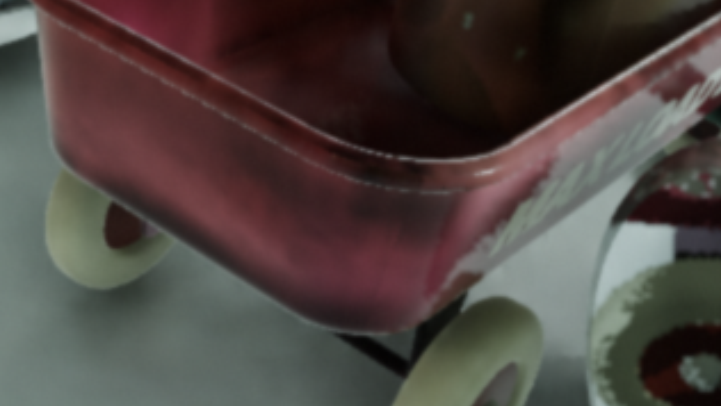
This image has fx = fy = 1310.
### Next, the distance between the red toy wagon at (238, 53) and pixel (46, 188).
It's about 3.4cm.

### Can you tell if pixel (683, 83) is more than 10cm away from the camera?
Yes

### What distance separates pixel (108, 183) from pixel (635, 350)?
Close to 4.9cm.

### Measure how far pixel (683, 83) and pixel (509, 270) are from each other.
About 4.2cm, straight-line.

### Next: pixel (46, 188) or pixel (416, 126), which is closer to the camera?
Pixel (416, 126) is the nearer one.

### From the camera, how far is the red toy wagon at (238, 53)?
Close to 14.1cm.

### How far away from the viewer does pixel (509, 270) sit?
Close to 16.5cm.

